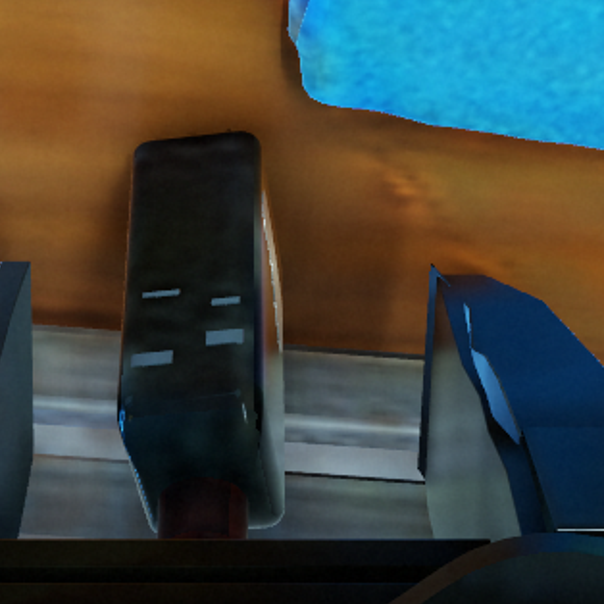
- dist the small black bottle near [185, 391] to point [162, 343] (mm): 7
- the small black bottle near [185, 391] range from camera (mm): 137
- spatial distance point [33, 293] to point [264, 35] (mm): 52
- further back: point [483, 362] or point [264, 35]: point [264, 35]
